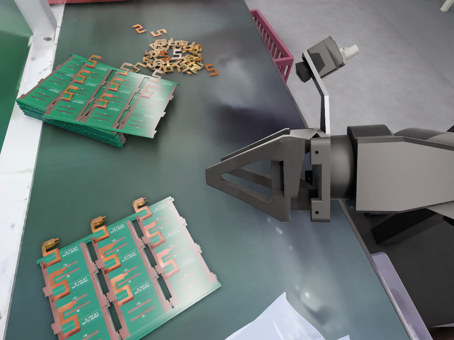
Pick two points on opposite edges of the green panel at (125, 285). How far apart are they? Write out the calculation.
Actual size ~ 13.0 cm
Edge pixels: (94, 218), (146, 330)
Size in pixels = sqrt((146 - 94)**2 + (330 - 218)**2) = 123 px
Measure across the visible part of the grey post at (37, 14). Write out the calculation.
Actual size ~ 4.9 cm
Edge pixels: (26, 21), (50, 7)
Size in pixels = sqrt((50 - 26)**2 + (21 - 7)**2) = 28 px
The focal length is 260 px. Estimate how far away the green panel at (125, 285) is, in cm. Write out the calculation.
Depth = focal length * actual size / size in pixels = 260 * 13.0 / 123 = 27.5 cm
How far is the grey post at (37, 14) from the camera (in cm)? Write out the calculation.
Depth = focal length * actual size / size in pixels = 260 * 4.9 / 28 = 45.5 cm
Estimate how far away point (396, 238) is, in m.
0.777
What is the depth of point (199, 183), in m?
0.329
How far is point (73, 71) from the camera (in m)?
0.384
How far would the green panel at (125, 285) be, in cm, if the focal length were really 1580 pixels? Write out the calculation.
Depth = focal length * actual size / size in pixels = 1580 * 13.0 / 123 = 167.0 cm
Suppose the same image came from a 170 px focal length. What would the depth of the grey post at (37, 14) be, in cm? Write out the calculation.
Depth = focal length * actual size / size in pixels = 170 * 4.9 / 28 = 29.8 cm
